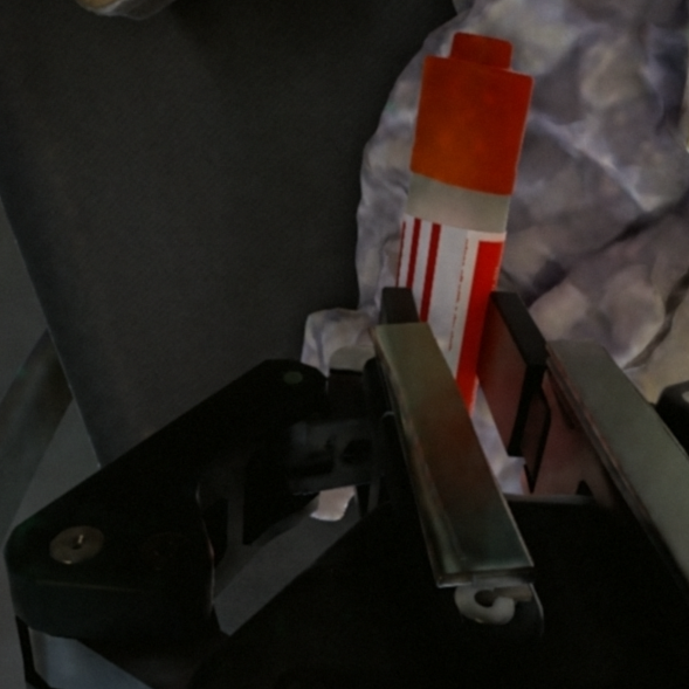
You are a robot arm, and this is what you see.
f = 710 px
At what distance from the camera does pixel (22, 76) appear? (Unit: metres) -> 0.213 metres
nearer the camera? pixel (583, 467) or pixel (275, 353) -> Pixel (583, 467)
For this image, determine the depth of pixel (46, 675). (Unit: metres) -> 0.085 metres
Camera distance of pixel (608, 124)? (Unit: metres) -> 0.164 metres
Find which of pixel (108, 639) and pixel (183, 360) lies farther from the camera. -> Pixel (183, 360)
